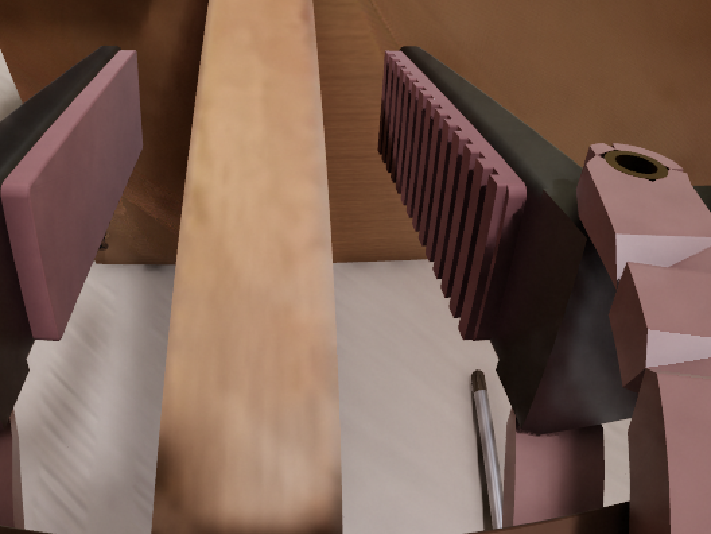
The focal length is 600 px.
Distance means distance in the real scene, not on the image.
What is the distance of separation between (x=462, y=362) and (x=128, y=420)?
0.143 meters

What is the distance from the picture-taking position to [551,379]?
0.054 meters

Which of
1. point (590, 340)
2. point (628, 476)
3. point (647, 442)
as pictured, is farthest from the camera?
point (628, 476)

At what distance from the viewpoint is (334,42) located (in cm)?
16.9

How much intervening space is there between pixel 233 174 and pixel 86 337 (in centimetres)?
20.3

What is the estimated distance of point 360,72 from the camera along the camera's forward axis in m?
0.181

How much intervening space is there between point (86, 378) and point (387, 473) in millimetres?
132

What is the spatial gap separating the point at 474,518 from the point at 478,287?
0.636 ft

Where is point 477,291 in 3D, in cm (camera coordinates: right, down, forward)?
(1.3, 0.3, 6.4)

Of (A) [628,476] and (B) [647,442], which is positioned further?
(A) [628,476]

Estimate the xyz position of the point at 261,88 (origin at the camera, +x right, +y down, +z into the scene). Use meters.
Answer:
(-0.014, -0.027, 0.087)

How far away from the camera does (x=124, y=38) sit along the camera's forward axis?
0.518ft

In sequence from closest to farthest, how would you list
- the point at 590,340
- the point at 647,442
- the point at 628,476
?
1. the point at 647,442
2. the point at 590,340
3. the point at 628,476

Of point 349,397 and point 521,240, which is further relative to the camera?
point 349,397

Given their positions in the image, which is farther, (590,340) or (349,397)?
(349,397)

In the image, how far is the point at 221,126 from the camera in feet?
0.271

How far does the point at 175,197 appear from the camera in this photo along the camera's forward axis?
227 millimetres

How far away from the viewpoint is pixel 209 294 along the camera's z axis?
0.227ft

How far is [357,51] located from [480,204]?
0.126 meters

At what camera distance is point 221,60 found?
0.090 meters

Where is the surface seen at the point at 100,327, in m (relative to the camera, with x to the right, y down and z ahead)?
(-0.112, 0.030, 0.251)

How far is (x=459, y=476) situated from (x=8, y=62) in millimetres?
226

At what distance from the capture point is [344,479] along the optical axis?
23.0 centimetres
